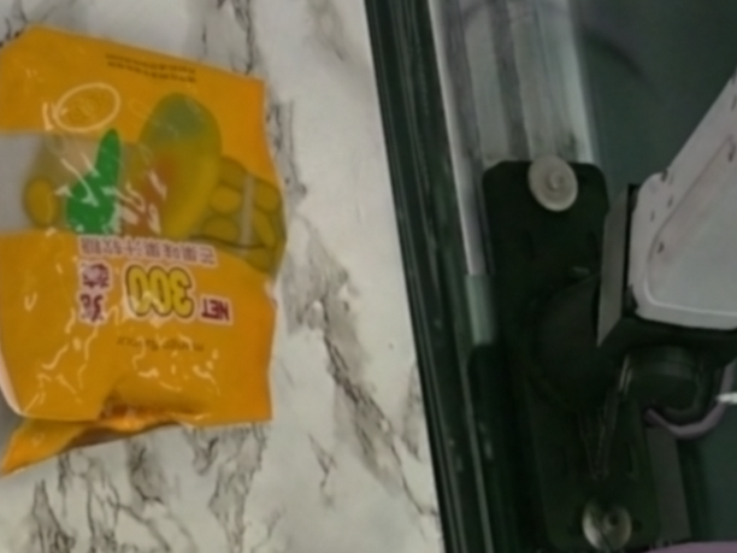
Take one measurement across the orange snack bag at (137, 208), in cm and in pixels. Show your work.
Physical size ≈ 18.0 cm
Opposite edges: (137, 46), (137, 436)
Size in pixels = 436 - 46 = 390 px
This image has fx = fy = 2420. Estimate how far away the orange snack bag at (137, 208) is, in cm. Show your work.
Distance from the camera = focal length · physical size / size in pixels = 2420 · 18.0 / 390 = 111.7 cm
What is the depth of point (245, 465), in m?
1.135
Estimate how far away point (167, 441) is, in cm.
111.7
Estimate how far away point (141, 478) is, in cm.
110.6
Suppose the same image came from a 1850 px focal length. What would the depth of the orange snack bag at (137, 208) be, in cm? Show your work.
Distance from the camera = focal length · physical size / size in pixels = 1850 · 18.0 / 390 = 85.4 cm
